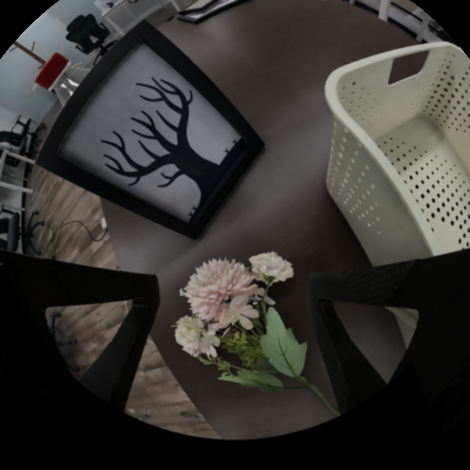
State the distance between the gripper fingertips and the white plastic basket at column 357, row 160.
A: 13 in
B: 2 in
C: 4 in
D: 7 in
C

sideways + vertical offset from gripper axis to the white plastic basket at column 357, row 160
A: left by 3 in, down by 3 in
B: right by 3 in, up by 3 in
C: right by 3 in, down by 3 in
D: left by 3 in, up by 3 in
B

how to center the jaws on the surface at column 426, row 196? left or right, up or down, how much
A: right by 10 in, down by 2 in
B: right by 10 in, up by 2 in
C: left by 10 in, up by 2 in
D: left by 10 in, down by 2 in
B

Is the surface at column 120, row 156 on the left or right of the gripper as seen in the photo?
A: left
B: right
A

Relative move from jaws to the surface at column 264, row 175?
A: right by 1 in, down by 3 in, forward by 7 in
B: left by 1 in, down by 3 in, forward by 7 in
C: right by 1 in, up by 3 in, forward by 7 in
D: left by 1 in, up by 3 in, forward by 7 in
C

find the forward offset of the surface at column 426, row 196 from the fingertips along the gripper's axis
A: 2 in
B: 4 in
B

